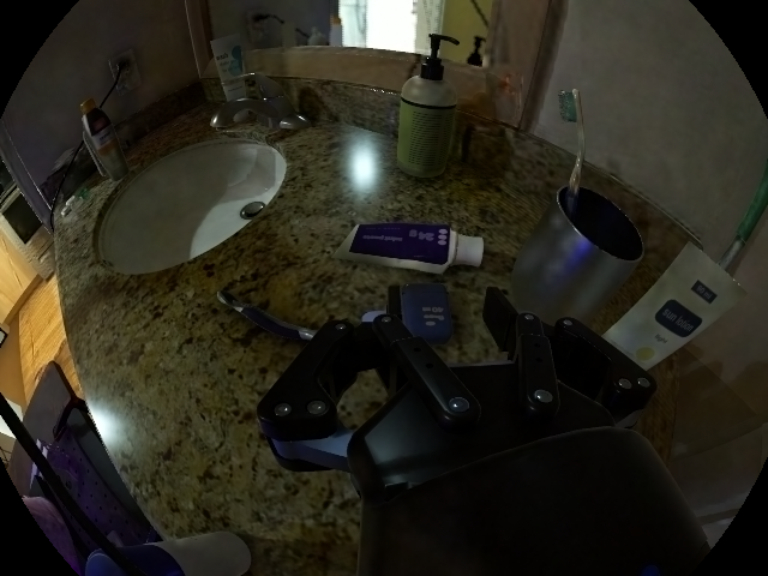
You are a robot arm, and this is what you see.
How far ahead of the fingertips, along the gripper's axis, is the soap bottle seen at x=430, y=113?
Something like 17.8 cm.

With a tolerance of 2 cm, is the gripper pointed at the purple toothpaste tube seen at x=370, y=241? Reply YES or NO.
NO

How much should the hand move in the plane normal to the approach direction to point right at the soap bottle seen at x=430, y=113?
It's 1.3 cm to the right and 14.0 cm up in the gripper's frame.

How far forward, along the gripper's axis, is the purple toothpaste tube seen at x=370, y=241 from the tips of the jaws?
Looks like 11.4 cm.

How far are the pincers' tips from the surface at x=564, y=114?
About 16.2 cm.

